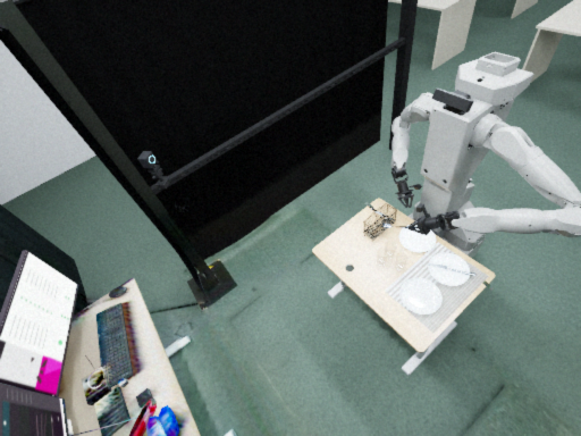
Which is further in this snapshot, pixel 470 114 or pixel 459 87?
pixel 459 87

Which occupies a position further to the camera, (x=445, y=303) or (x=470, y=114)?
(x=445, y=303)

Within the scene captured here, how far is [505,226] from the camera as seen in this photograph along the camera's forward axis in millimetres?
1289

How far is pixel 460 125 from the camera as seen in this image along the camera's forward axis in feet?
4.550

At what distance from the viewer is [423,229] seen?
1.450m

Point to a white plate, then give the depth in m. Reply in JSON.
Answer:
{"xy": [430, 295], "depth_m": 1.601}

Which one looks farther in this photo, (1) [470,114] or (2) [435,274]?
(2) [435,274]

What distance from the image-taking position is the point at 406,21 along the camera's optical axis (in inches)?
92.27

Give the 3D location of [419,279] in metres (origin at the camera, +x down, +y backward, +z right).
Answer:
(0.329, -1.657, 0.684)

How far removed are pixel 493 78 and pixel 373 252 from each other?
3.326 feet

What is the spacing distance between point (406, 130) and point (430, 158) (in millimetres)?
429

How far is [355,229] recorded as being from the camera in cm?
194.8

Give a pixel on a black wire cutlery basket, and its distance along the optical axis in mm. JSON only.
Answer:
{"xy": [373, 236], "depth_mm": 1819}

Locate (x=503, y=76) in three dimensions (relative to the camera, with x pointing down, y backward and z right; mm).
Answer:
(-613, -1353, 923)

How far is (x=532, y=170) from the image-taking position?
1.299 m

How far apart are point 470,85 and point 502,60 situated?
0.198 meters

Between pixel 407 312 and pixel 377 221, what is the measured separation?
1.877 feet

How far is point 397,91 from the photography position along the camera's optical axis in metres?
2.793

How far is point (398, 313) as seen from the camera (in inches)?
62.18
